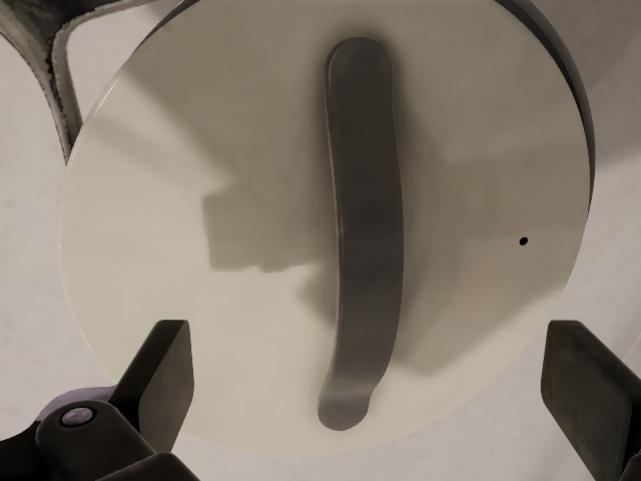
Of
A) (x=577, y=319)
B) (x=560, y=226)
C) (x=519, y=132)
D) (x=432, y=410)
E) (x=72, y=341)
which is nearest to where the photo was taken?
(x=519, y=132)

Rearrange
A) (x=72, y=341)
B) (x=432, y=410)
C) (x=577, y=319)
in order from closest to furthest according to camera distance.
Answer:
(x=432, y=410) → (x=72, y=341) → (x=577, y=319)

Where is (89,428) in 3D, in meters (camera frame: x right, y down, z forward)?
(-0.035, 0.029, 0.085)

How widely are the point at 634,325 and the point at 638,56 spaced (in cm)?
20.5

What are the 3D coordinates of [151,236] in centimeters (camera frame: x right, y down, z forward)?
(-5.7, -0.1, 18.8)

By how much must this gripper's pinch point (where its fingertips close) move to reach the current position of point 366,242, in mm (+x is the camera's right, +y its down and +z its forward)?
(3, -24, 27)

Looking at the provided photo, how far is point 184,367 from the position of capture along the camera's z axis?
5.05 inches

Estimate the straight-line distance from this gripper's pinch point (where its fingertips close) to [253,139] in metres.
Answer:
0.074

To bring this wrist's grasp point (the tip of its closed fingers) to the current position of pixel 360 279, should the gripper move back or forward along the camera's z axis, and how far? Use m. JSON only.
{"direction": "forward", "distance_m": 0.030}

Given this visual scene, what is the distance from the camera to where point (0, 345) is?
32.0 centimetres

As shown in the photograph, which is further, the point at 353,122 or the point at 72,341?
the point at 72,341

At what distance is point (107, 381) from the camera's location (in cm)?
34.6

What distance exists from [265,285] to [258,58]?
8.0 centimetres

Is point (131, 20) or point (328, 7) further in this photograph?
point (131, 20)

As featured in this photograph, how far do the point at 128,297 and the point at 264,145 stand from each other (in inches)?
2.86

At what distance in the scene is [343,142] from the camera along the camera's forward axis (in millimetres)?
173

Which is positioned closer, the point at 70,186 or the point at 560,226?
the point at 70,186

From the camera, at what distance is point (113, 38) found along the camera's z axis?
26.3cm

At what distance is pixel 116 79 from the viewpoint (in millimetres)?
165

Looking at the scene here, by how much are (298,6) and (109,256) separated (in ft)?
0.336

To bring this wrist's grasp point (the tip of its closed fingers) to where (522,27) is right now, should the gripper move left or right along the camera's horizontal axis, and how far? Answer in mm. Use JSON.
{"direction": "right", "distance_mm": 56}

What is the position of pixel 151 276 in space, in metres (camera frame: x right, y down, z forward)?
(-0.059, 0.013, 0.194)

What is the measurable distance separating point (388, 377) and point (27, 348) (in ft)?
0.719

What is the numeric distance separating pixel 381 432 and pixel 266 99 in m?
0.159

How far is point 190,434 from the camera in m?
0.229

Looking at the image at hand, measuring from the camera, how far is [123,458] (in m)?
0.078

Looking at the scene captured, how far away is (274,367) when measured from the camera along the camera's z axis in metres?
0.222
